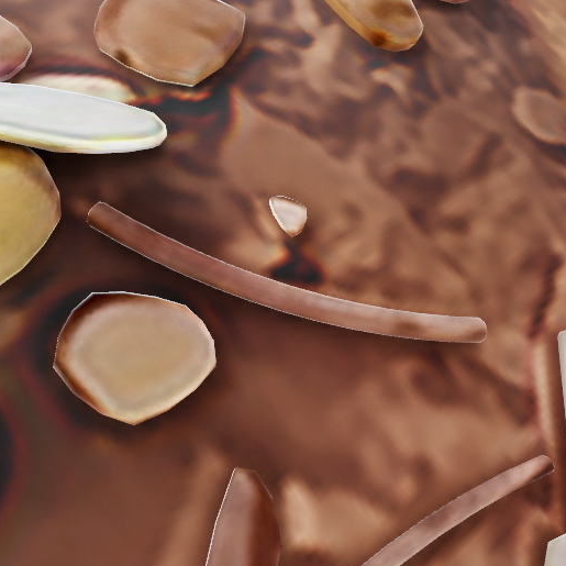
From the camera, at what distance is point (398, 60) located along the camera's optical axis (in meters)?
0.152

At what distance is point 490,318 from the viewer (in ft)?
0.415

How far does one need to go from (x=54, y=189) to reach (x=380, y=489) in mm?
90

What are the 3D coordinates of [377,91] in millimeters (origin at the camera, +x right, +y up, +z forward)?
(28, 57, 144)

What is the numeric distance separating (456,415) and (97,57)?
0.403 feet

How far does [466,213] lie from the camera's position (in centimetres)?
13.7

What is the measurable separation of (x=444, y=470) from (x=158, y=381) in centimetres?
6.2

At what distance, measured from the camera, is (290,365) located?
107mm

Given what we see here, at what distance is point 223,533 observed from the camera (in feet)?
0.290

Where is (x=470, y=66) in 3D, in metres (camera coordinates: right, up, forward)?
(0.060, 0.070, 0.160)

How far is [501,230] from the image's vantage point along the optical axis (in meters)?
0.138

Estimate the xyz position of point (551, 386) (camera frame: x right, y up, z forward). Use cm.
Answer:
(6.2, -2.4, 12.5)

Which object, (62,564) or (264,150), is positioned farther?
(264,150)

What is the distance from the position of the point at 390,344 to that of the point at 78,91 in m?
0.097

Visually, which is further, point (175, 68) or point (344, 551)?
point (175, 68)

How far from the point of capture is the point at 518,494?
11.2cm

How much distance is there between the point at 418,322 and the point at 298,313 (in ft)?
0.088

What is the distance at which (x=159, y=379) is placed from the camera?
0.292 feet

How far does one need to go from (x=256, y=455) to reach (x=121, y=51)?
0.334 feet

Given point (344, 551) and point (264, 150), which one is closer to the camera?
point (344, 551)

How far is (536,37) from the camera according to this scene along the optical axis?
176mm
